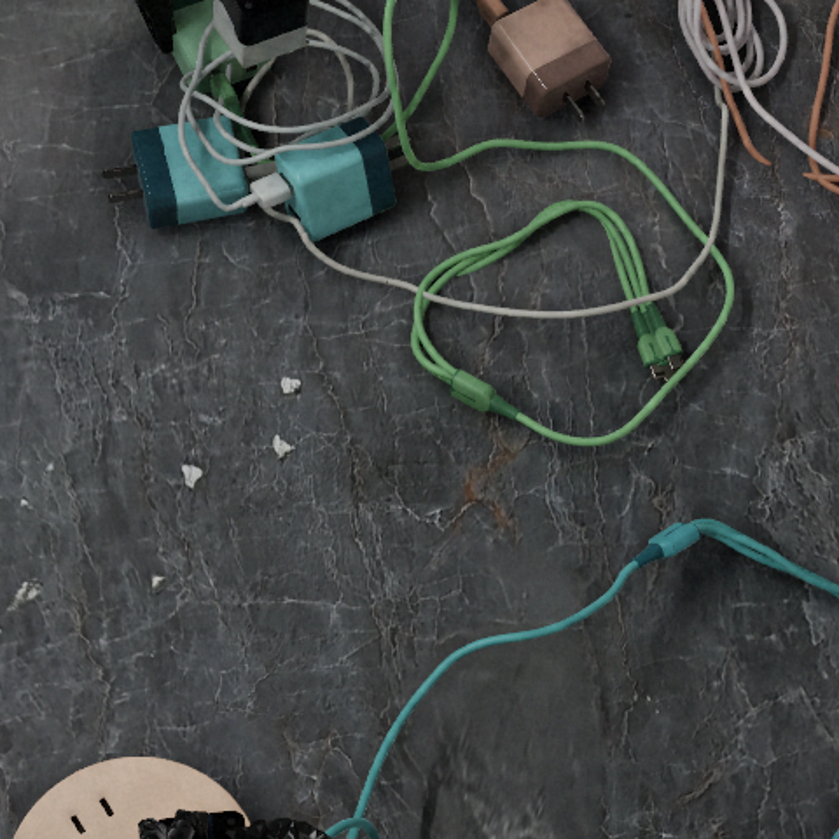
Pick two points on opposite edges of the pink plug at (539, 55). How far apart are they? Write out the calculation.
Real span ≈ 4.4 cm
Edges: (508, 79), (583, 23)
Span in the image = √((583 - 508)² + (79 - 23)²) = 94 px
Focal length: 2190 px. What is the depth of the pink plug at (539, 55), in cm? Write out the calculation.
Depth = focal length × real span / span in the image = 2190 × 4.4 / 94 = 102.5 cm
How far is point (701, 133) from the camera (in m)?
1.055
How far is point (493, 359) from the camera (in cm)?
99.4
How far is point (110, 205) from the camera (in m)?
0.998
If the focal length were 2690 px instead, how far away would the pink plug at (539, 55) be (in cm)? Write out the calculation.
Depth = focal length × real span / span in the image = 2690 × 4.4 / 94 = 125.9 cm
